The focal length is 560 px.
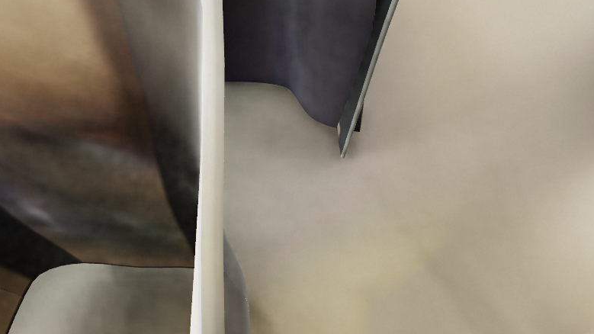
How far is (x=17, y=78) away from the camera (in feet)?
0.401

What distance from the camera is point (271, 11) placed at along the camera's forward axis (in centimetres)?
27.4

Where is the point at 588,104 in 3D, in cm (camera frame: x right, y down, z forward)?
(17.2, -3.7, 35.4)

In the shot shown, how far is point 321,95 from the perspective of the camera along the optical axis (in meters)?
0.302

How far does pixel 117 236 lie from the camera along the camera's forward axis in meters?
0.228

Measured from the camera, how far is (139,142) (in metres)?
0.149

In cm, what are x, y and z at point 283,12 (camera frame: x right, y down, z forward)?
(-0.7, -7.3, 26.9)

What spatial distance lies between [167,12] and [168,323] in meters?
0.229

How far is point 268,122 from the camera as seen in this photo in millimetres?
339

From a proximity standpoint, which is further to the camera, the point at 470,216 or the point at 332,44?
the point at 470,216

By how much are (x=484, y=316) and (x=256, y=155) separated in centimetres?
15.3

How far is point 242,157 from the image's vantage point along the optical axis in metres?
0.329

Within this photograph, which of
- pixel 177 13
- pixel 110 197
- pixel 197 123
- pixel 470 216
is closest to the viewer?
pixel 177 13

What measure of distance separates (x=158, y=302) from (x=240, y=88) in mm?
139

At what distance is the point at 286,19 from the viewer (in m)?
0.271

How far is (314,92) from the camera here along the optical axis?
0.303 metres

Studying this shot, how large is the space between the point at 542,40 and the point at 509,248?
139 mm

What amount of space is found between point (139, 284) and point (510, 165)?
22.3 centimetres

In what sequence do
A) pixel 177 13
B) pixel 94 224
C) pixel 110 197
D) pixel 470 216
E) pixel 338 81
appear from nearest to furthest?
pixel 177 13 → pixel 110 197 → pixel 94 224 → pixel 338 81 → pixel 470 216

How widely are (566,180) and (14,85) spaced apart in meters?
0.303

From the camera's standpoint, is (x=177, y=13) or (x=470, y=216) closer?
(x=177, y=13)

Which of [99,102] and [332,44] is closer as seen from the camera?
[99,102]

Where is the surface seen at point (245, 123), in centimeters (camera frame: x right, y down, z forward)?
(-3.2, -2.6, 33.8)
